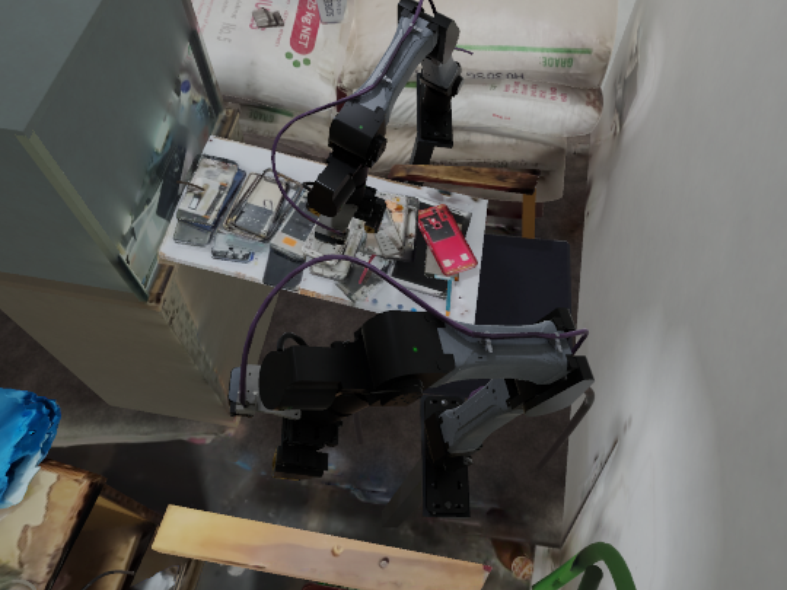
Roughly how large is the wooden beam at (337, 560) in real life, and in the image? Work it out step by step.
Actual span: about 51.9 cm
Opposite edges: (159, 527), (482, 587)
Span in pixels = sqrt((482 - 159)^2 + (587 - 527)^2) = 329 px
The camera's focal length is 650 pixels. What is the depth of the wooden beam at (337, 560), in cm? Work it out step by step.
Distance = focal length * actual span / span in pixels = 650 * 51.9 / 329 = 102.5 cm
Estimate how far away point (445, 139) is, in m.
1.45
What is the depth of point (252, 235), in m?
1.26
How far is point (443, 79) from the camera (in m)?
1.31
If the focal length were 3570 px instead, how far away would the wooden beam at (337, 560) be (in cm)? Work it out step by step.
Distance = focal length * actual span / span in pixels = 3570 * 51.9 / 329 = 563.2 cm
